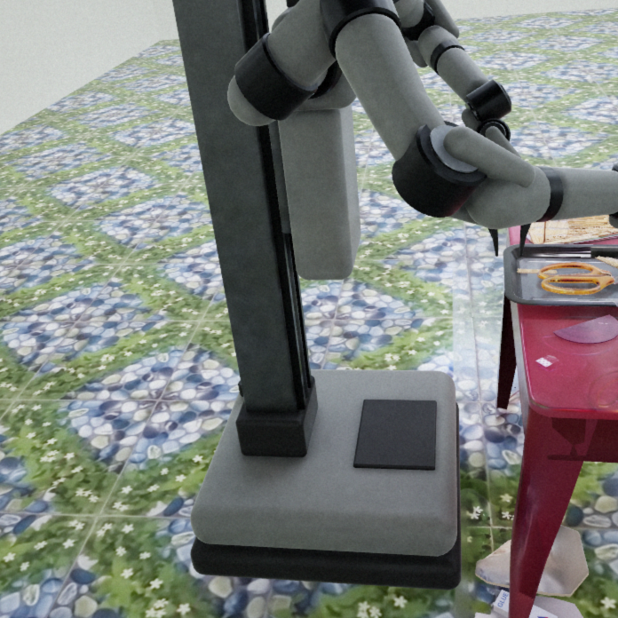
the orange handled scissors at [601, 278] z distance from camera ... 118.7 centimeters
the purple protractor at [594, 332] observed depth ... 108.5 centimeters
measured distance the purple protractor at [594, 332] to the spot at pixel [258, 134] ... 58.2 centimeters
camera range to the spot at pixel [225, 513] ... 130.2 centimeters
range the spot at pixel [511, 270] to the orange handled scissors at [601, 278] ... 14.3 centimeters
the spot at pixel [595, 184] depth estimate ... 84.1 centimeters
